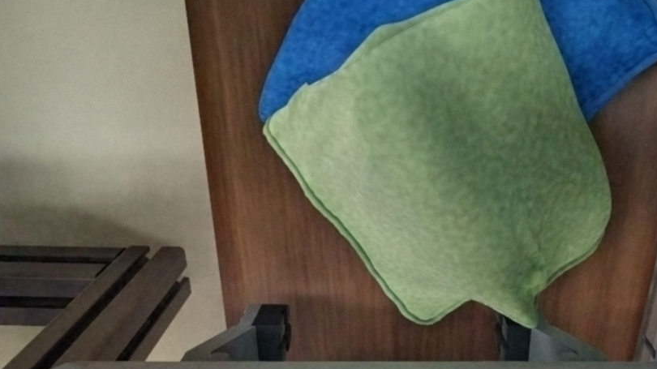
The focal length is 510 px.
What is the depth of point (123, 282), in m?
0.32
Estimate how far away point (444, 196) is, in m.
0.14
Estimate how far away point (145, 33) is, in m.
0.30
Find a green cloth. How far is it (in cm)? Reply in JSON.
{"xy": [496, 208], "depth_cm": 14.0}
